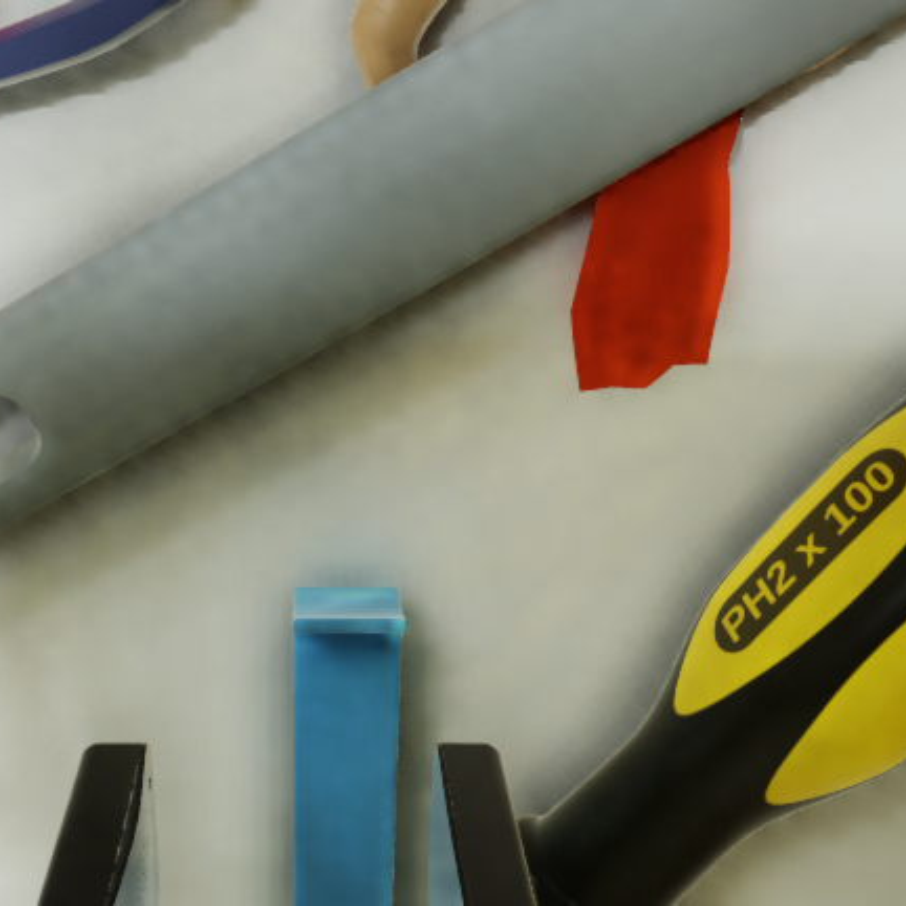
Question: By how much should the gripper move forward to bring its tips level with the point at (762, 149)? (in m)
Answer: Roughly 0.029m

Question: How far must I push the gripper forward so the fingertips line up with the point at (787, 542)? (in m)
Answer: Roughly 0.015m

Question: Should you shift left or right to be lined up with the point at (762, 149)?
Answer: Right

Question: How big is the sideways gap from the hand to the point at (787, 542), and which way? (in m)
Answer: Right by 0.056m

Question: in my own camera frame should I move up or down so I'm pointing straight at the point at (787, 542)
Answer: Up

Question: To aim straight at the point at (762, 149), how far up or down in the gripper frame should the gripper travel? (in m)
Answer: Up by 0.068m

